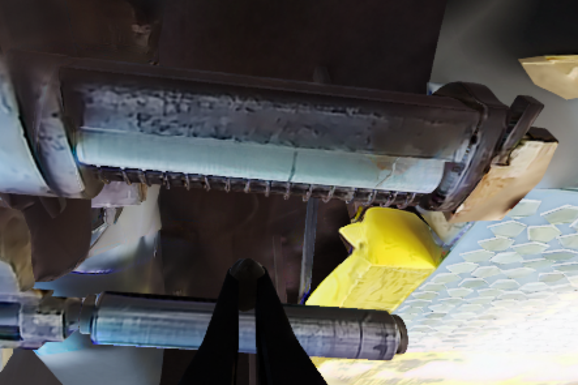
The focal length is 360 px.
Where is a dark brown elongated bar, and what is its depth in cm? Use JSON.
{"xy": [159, 98], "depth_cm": 20.9}
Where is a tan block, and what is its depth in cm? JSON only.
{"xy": [540, 149], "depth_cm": 22.3}
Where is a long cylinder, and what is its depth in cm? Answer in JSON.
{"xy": [189, 328], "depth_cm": 28.0}
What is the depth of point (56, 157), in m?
0.22
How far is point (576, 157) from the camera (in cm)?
50.3
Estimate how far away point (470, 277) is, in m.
0.72
